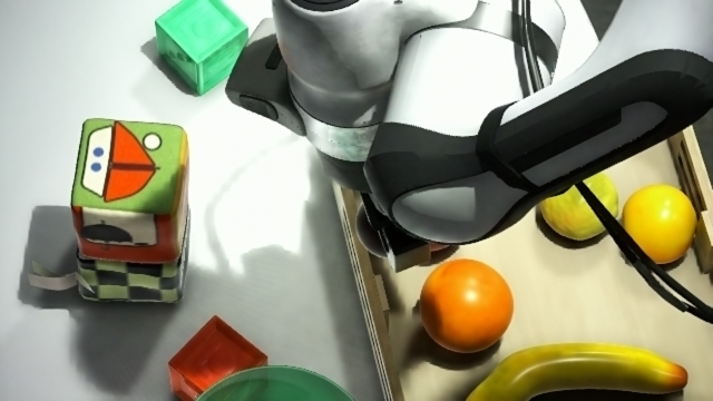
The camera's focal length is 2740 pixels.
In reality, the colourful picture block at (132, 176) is 9cm wide.
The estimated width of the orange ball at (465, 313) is 7cm.
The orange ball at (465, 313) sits 205cm from the camera.
